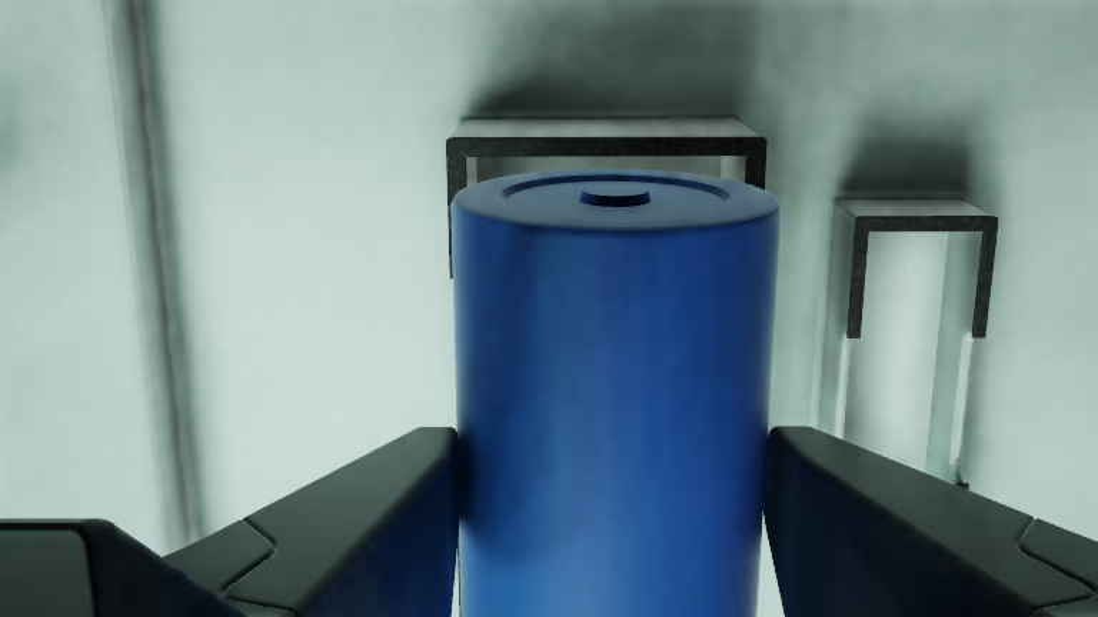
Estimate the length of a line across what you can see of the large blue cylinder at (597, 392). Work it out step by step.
Real size: about 3.0 cm
Edges: (456, 392), (770, 392)
Size in the image = 770 - 456 = 314 px
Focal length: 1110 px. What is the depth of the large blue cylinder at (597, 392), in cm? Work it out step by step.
Distance = focal length * real size / size in the image = 1110 * 3.0 / 314 = 10.6 cm
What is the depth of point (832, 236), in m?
0.156
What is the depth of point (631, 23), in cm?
15.0
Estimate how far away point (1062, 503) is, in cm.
16.9
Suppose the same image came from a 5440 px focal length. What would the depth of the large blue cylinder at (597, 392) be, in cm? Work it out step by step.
Distance = focal length * real size / size in the image = 5440 * 3.0 / 314 = 52.0 cm
